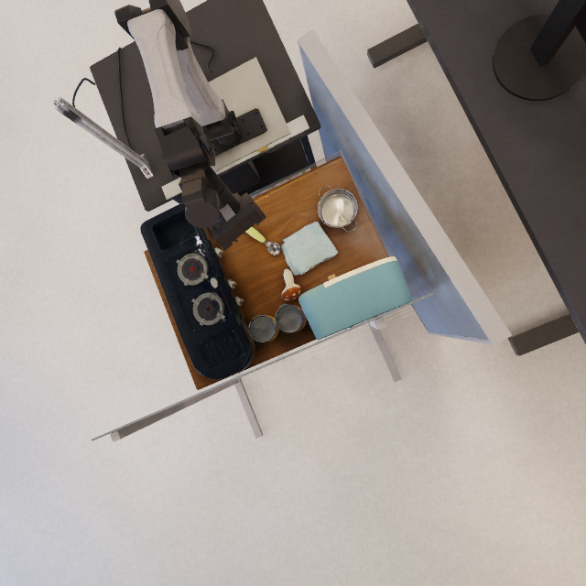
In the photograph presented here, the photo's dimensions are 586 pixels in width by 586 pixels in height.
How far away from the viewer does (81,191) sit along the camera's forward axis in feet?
6.431

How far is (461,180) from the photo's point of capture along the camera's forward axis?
1677 millimetres

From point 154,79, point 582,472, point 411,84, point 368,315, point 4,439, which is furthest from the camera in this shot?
point 4,439

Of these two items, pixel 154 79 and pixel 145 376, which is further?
pixel 145 376

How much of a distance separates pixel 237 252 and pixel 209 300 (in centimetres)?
14.9

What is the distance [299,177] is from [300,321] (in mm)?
382

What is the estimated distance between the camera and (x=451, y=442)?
161.5 cm

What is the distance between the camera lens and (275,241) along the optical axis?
1085 mm

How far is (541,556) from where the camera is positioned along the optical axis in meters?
1.537

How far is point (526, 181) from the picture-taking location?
3.103ft

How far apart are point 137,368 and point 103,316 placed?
291 mm

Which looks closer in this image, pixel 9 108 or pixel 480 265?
pixel 480 265

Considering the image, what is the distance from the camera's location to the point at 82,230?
1.945 m

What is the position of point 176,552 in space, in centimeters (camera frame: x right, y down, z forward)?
(-49.2, 109.3, 176.6)

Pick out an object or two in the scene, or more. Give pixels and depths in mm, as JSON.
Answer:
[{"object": "dark navy toy stove", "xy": [215, 309], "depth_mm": 1051}, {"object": "silver metal pot", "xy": [337, 211], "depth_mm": 1061}, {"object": "light blue folded towel", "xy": [320, 249], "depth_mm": 1053}, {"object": "mushroom", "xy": [291, 289], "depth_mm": 1020}]

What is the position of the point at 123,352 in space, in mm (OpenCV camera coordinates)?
(-757, 263, 1869)

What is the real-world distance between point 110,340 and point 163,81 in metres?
1.455

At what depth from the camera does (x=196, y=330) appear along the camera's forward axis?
3.466ft
